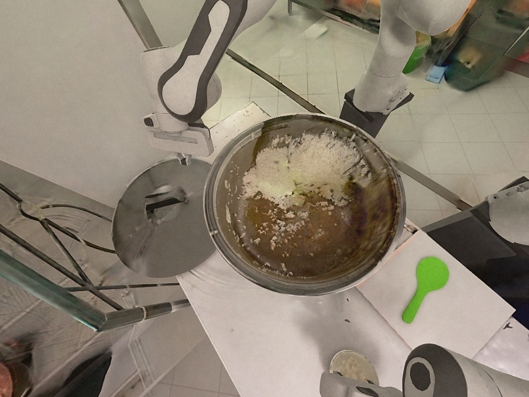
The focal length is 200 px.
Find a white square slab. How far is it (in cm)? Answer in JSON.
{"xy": [440, 317], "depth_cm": 53.0}
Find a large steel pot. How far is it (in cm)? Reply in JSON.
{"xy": [317, 188], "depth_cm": 68.9}
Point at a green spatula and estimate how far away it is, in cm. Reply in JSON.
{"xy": [436, 274], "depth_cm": 56.8}
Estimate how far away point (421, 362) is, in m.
0.286
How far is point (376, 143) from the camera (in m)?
0.525
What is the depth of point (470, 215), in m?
0.640
